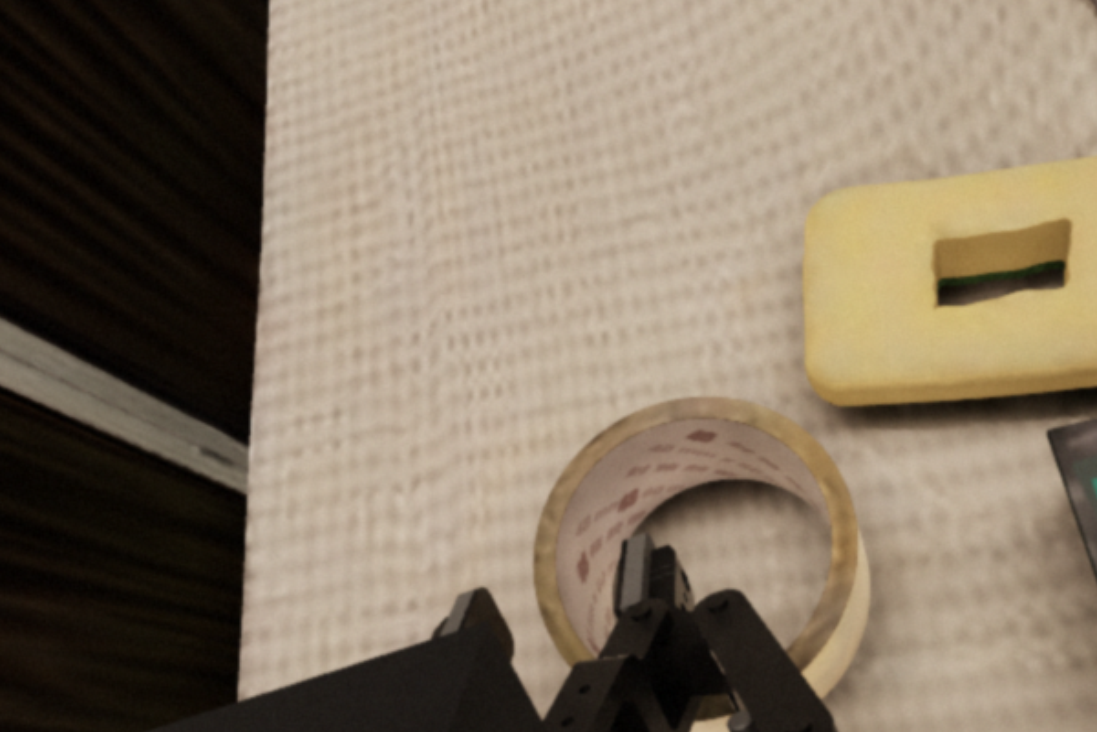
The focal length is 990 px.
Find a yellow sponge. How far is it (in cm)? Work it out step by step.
Location: (852, 344)
Opposite edges: (985, 172), (1011, 395)
Span in the image = √((1011 − 985)² + (395 − 172)²) = 225 px
Physical span ≈ 7.1 cm
Distance from the camera = focal length × physical span / span in the image = 990 × 7.1 / 225 = 31.2 cm
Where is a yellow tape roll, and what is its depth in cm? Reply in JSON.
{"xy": [587, 505], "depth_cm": 29.2}
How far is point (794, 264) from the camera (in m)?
0.352
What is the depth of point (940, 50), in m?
0.367
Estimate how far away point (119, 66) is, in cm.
70.8
